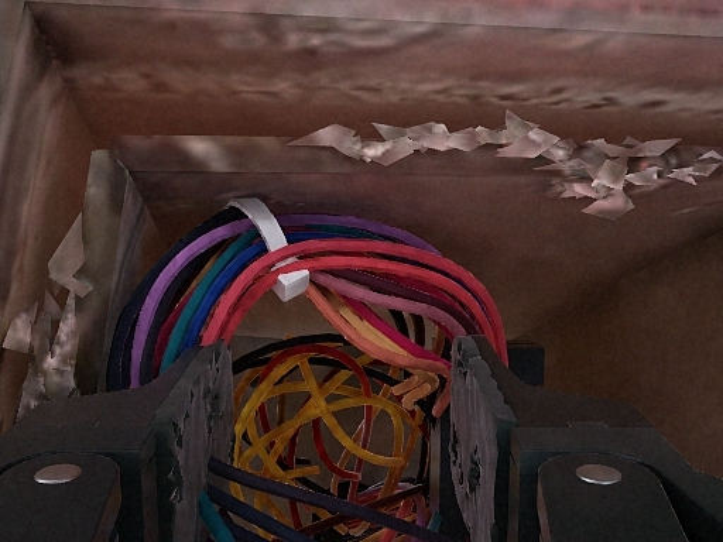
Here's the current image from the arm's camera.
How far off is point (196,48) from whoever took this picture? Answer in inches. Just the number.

4.5

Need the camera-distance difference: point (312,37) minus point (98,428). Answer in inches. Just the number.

1.0

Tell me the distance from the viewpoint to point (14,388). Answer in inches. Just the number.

4.5

